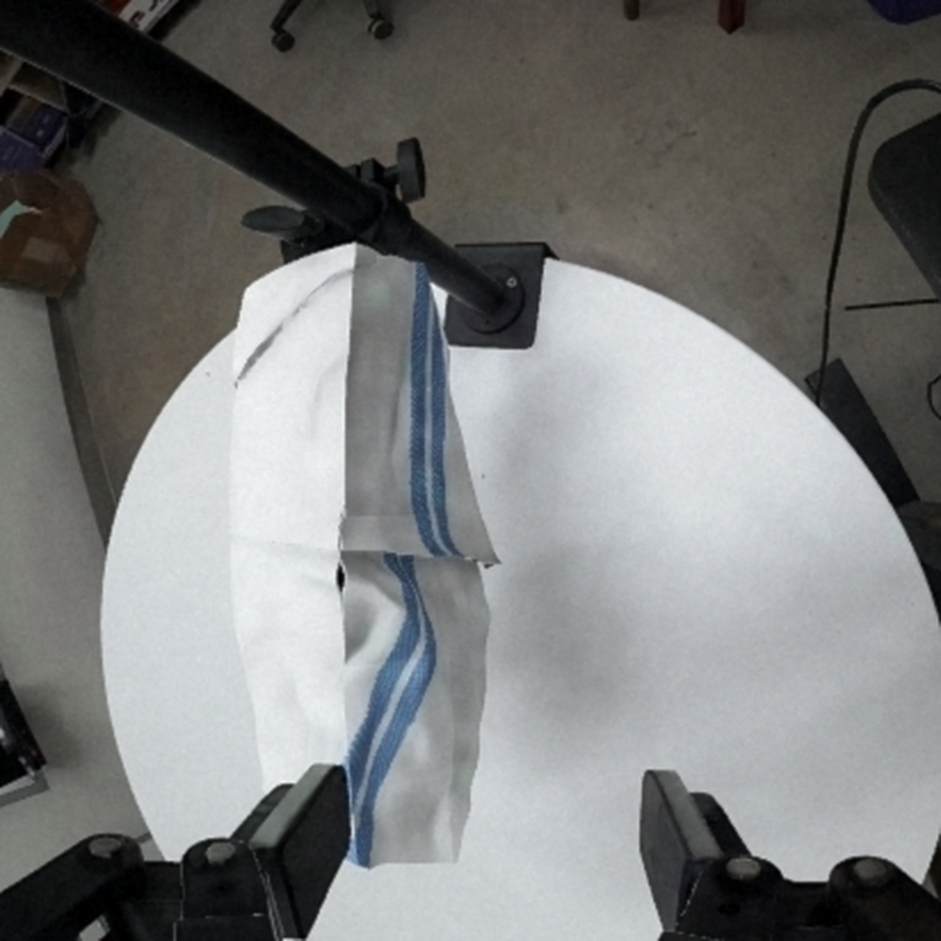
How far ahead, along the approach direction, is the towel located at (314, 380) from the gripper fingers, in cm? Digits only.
10.3
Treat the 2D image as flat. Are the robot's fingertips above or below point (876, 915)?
Above.
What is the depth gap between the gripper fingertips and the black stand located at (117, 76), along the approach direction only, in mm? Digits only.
20
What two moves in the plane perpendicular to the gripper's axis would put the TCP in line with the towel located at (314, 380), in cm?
left: 7.3, up: 10.7
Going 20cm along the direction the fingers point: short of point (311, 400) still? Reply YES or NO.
NO.
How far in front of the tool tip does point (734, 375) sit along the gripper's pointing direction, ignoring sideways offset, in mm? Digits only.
301
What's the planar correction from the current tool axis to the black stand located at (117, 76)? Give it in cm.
left: 12.6, up: 19.9
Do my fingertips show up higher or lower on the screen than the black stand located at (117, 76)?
Lower.
